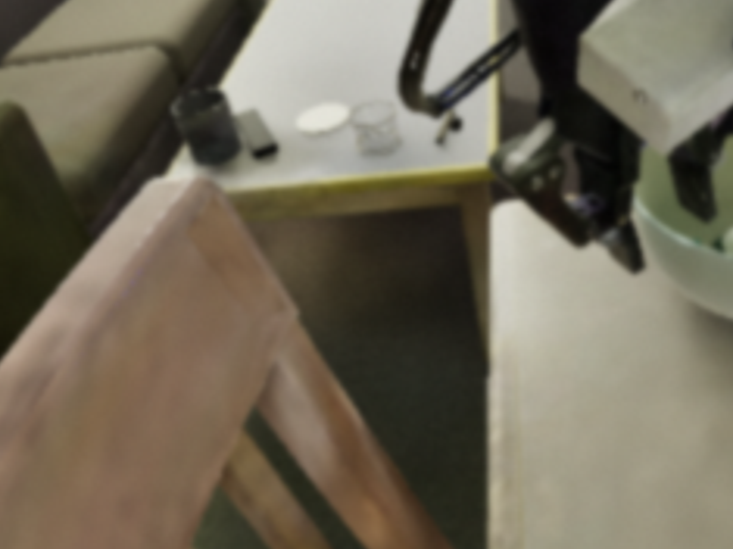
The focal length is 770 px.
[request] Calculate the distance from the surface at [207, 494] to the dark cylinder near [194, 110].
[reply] Just about 106 centimeters.
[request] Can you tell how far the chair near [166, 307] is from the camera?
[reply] Around 35 centimeters.
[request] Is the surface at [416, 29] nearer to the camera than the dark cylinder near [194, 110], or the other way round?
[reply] the surface at [416, 29]
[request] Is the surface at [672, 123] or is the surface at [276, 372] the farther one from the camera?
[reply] The more distant is the surface at [276, 372].
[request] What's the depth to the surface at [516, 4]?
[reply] Looks like 28 centimeters.
